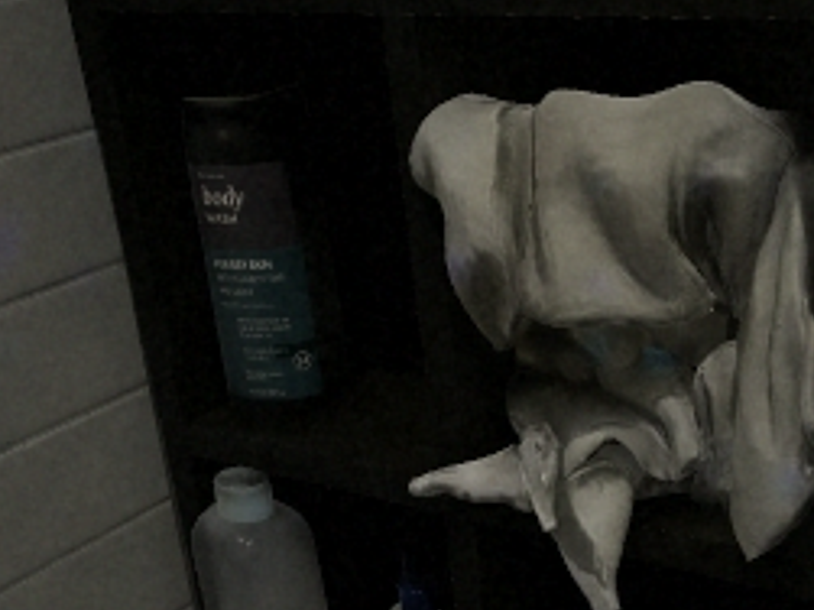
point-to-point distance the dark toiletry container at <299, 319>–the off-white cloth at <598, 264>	25.9 cm
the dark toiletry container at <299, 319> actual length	18.0 cm
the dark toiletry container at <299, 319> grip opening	7.0 cm
